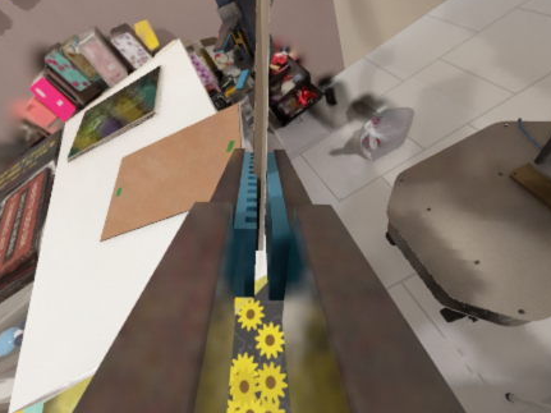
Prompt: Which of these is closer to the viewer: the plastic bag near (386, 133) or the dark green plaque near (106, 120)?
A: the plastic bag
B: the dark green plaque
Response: B

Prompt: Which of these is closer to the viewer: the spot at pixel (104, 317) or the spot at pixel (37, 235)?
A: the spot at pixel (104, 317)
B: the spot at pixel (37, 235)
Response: A

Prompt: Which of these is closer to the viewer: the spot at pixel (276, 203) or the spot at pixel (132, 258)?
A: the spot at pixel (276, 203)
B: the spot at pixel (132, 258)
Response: A

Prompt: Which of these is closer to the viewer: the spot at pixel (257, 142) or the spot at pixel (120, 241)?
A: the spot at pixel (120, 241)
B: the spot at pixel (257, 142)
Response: B

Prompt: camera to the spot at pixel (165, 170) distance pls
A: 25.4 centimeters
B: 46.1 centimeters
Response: B

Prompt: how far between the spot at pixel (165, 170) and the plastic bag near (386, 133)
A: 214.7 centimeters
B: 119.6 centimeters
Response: B

